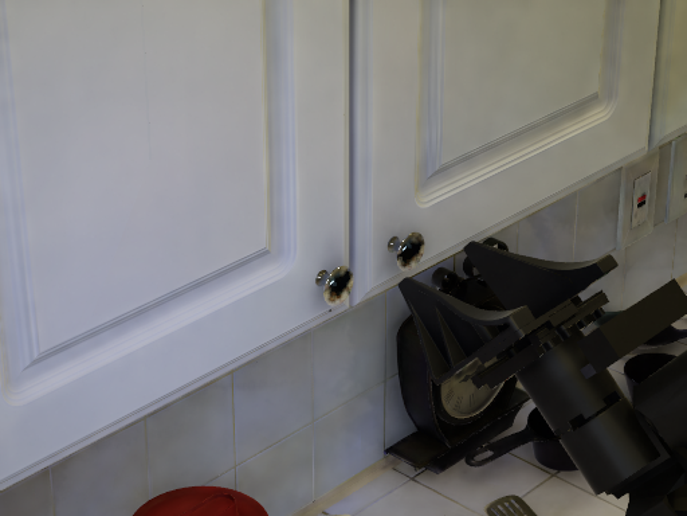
Question: What's the as-the-crow-flies distance from the spot at 16,106 to the spatula at pixel 501,503? (in meters) A rough figure will do. Number only.
Answer: 1.0

Question: Am I right that the spatula at pixel 501,503 is closer to the camera than the spot at 472,184, or not?
Answer: No

Question: Can you tell me which is farther away, the spot at 388,210 or the spot at 16,106?
Answer: spot at 388,210

Question: camera to the spot at 647,6 distance pls
(in meters) A rough figure will do. Number only.
Answer: 1.5

Question: What's the depth to the spot at 326,343? (in meters) A rough figure will do. Number only.
Answer: 1.8

Question: How far from the camera would you say the spot at 580,234 is? (in meters) A rough figure will do. Number only.
Answer: 2.1

